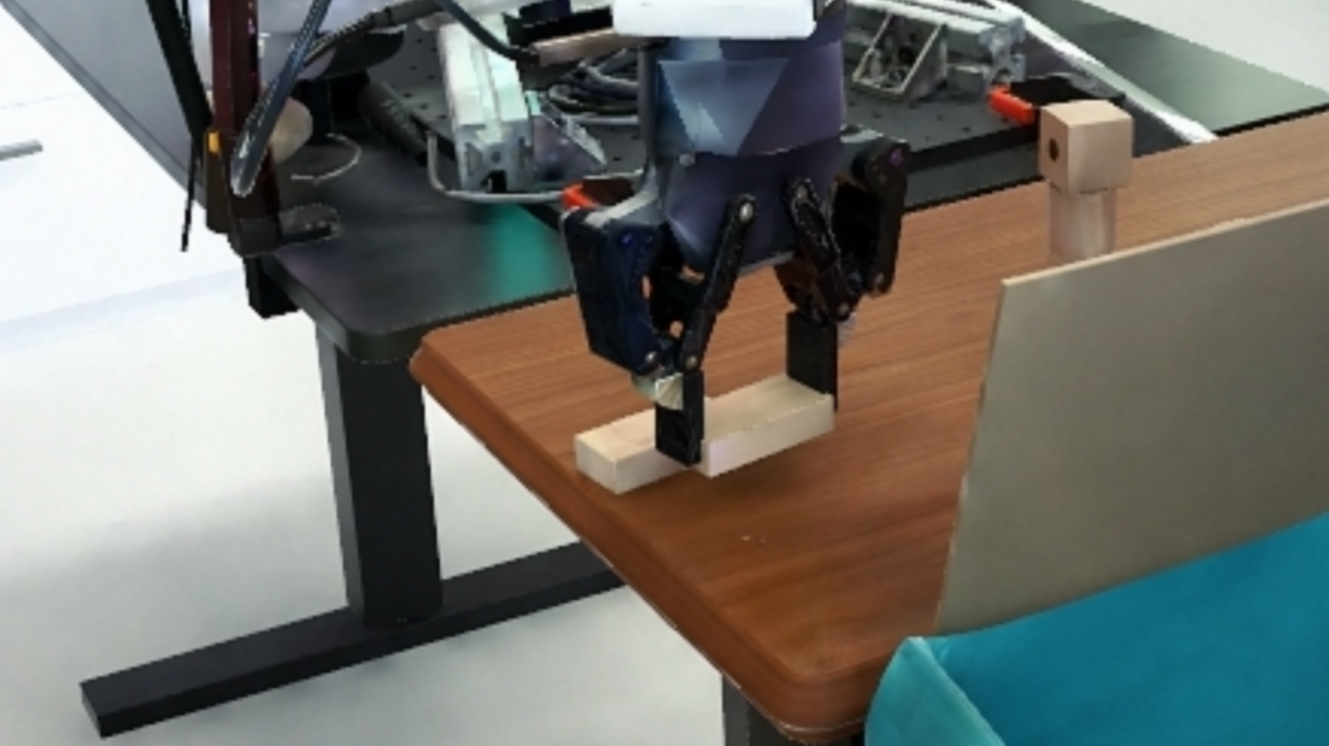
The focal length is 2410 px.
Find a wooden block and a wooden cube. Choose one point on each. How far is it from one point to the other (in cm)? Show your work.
Wooden block: pixel (781, 420), depth ≈ 88.9 cm
Wooden cube: pixel (1084, 153), depth ≈ 99.1 cm
Difference across the image ≈ 17.2 cm
Depth difference = 99.1 - 88.9 = 10.2 cm
Straight-line distance = sqrt(difference across the image^2 + depth difference^2) = sqrt(17.2^2 + 10.2^2) = 20.0 cm
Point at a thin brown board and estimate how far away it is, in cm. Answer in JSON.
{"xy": [1224, 325], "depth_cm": 72.5}
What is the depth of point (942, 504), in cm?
88.6
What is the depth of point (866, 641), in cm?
80.3
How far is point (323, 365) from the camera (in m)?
2.175
